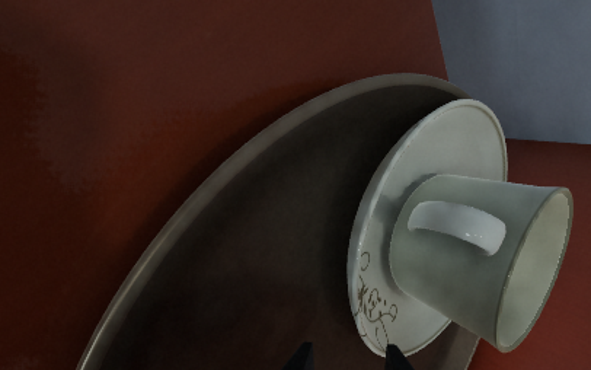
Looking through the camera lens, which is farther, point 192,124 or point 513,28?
point 513,28

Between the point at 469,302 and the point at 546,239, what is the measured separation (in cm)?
6.8

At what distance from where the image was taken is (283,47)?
110 mm

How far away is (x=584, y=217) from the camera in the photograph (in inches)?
10.45

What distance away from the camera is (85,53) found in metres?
0.083

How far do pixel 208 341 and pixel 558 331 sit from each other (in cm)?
28.2

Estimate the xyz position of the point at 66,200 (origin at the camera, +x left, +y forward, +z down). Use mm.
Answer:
(54, 85, 5)

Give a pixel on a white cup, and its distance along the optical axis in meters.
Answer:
[469, 232], 0.085 meters

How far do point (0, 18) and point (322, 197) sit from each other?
0.093 metres

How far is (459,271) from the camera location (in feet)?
0.348

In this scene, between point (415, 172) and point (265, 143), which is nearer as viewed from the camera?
point (265, 143)

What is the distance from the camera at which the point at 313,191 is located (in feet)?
0.402

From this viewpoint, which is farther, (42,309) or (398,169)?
(398,169)

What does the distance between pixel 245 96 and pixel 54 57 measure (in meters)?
0.045

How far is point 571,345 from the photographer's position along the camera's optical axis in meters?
0.202

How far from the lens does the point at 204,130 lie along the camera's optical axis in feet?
0.328

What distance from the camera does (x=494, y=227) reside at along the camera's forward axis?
0.276ft

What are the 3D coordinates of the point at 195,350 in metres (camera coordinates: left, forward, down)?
(0.033, 0.105, 0.058)
